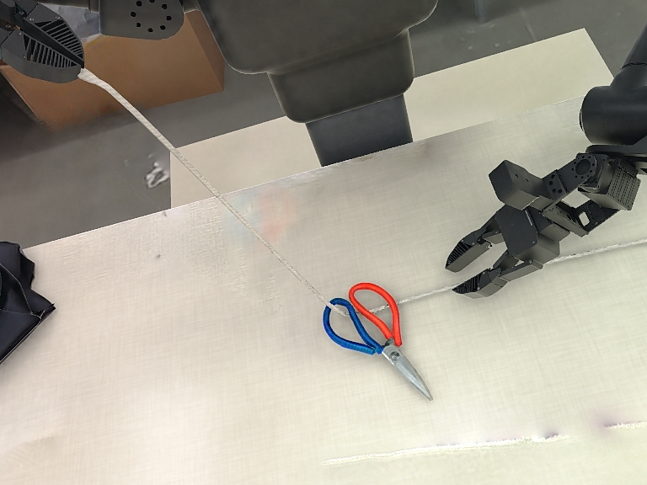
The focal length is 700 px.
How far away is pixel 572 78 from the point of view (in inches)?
63.37

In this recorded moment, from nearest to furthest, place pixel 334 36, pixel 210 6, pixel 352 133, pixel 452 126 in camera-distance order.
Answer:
pixel 210 6 → pixel 334 36 → pixel 352 133 → pixel 452 126

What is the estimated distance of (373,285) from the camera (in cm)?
101.2

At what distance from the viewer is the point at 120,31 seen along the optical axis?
95.0cm

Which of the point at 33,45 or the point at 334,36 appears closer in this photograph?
the point at 33,45

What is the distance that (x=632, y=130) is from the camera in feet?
2.73

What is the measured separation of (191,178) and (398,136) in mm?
672

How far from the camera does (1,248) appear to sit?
122.5 cm

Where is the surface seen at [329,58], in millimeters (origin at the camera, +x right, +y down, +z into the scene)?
(10, -281, 1065)

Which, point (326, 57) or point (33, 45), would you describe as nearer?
point (33, 45)

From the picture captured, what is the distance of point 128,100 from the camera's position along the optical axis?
2580mm

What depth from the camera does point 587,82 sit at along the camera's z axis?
5.221ft

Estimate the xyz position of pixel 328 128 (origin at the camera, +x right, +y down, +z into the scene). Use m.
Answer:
(0.008, -0.198, 1.210)

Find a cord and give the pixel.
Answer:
(91, 78)

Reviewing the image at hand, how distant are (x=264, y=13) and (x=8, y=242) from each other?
2.078ft

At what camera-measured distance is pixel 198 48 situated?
2.40m

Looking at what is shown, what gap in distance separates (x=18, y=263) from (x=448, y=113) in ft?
3.26

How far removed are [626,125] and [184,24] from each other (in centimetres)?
179.9
